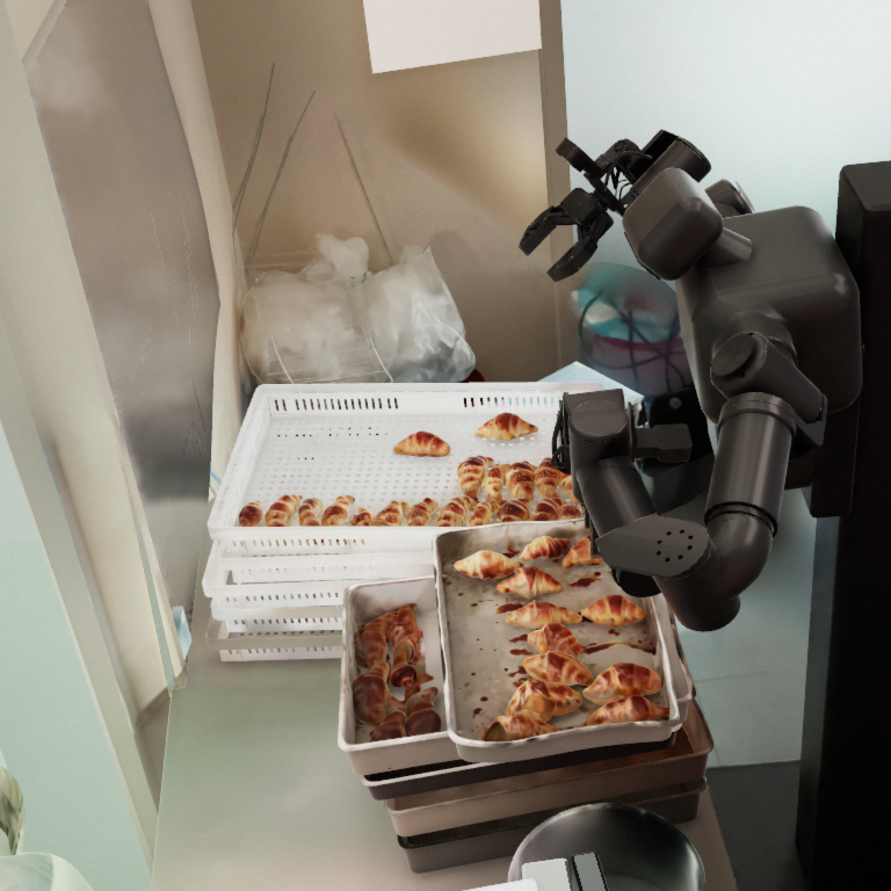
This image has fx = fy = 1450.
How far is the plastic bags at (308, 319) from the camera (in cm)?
348.4
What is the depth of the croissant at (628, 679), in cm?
185.6
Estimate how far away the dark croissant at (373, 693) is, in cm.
199.9
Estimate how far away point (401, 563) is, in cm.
223.5
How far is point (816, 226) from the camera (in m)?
1.96
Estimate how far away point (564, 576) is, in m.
2.09
